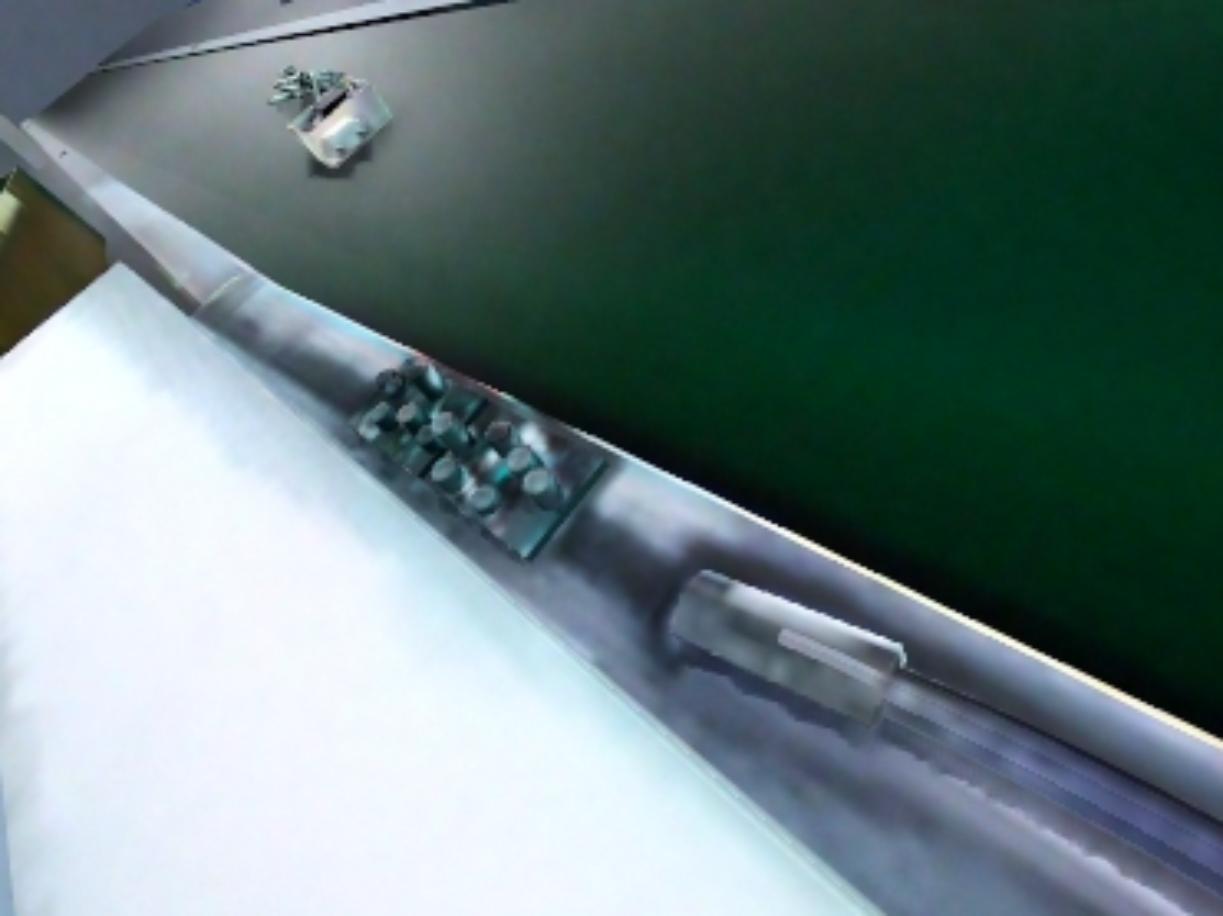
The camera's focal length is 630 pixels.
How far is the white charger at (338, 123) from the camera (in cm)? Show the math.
Physical size ≈ 6.5 cm
Edge pixels: (306, 150), (376, 92)
Apparent size = sqrt((376 - 306)^2 + (150 - 92)^2) = 91 px
Depth = focal length * physical size / apparent size = 630 * 6.5 / 91 = 45.0 cm
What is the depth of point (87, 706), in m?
0.113
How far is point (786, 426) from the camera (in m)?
0.164
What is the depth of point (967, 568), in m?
0.127
